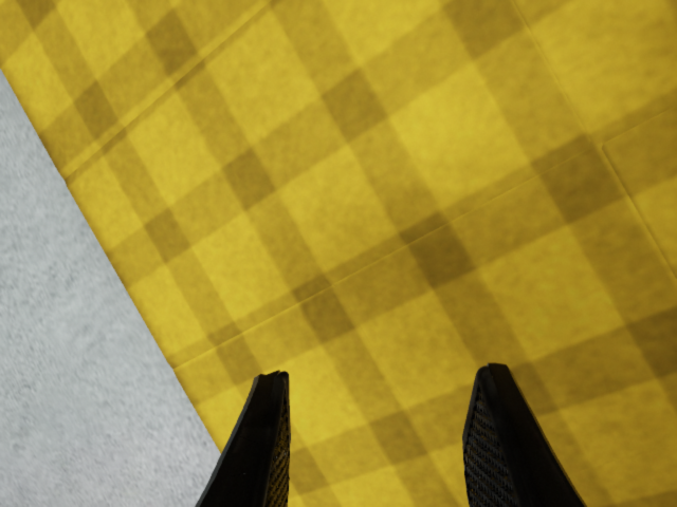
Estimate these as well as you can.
[request] Please identify which of pixel (211, 245) and pixel (63, 227) is nearest the camera.
[reply] Pixel (211, 245)
[request] Please identify which of pixel (587, 290) and pixel (214, 71) is nearest the camera.
[reply] Pixel (587, 290)
[request] Please identify which of pixel (296, 27) and pixel (43, 90) is nearest the camera.
[reply] Pixel (296, 27)
[request] Please tell me the depth of pixel (366, 81) as seen from the camera. (in cm)
[reply] 18.7 centimeters
